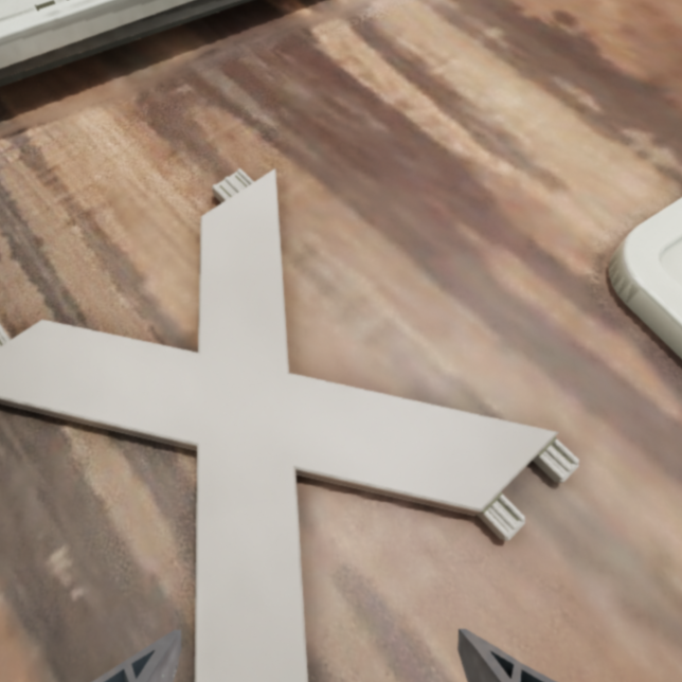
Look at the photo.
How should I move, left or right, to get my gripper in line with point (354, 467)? right
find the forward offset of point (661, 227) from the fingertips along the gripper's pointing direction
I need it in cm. about 12.0 centimeters
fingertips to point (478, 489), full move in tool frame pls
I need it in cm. 5.2 centimeters right; 0.1 centimeters up; 6.9 centimeters forward
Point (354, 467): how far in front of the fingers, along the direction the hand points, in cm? about 7.3 centimeters
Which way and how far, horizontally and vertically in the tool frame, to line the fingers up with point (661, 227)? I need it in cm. 13.6 centimeters right; 8.5 centimeters up
